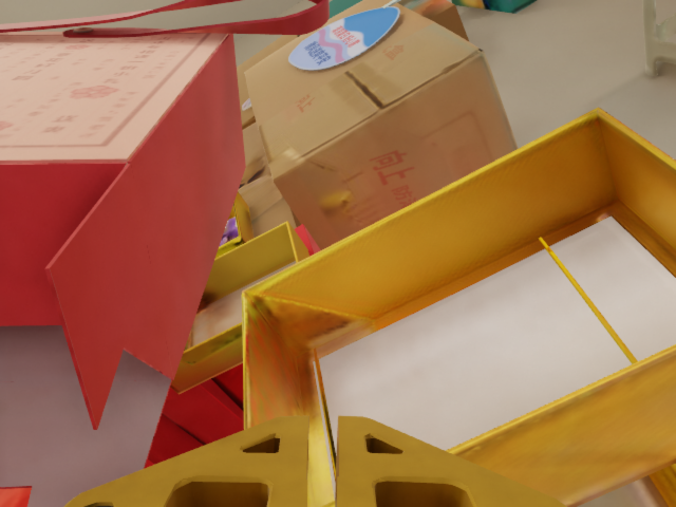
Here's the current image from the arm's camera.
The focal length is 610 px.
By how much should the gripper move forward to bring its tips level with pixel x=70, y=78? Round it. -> Something like 10 centimeters.
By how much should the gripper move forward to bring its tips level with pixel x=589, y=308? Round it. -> Something like 13 centimeters.
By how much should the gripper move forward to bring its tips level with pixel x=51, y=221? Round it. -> Something like 4 centimeters.
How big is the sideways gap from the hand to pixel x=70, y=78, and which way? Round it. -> Should be 7 centimeters left.
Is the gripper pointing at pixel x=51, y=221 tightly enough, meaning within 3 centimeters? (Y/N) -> N.
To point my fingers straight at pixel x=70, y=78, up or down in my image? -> Up from the camera's view.
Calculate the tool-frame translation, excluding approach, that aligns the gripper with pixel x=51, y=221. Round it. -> Go 5 centimeters left and 2 centimeters up.
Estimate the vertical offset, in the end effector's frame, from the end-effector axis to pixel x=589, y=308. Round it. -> Shift 6 centimeters down.
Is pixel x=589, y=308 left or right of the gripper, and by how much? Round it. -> It comes to 10 centimeters right.
